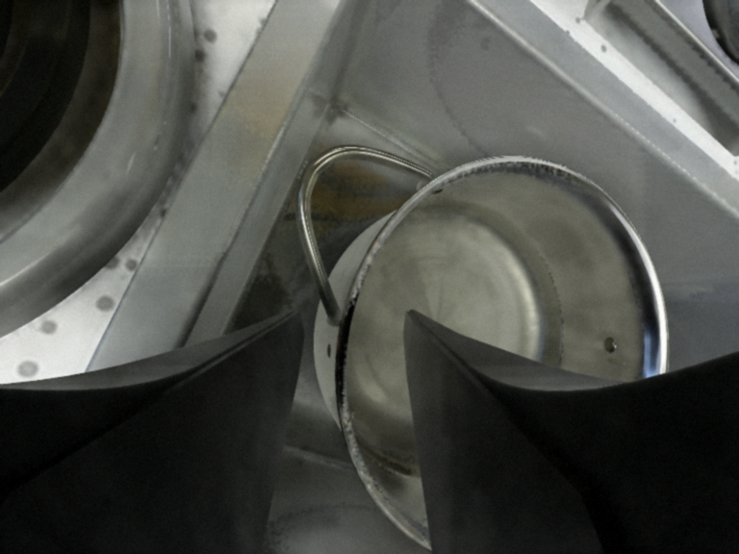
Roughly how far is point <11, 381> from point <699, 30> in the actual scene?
8.0 inches.
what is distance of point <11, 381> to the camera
3.0 inches.
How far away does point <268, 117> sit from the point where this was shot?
3.6 inches.
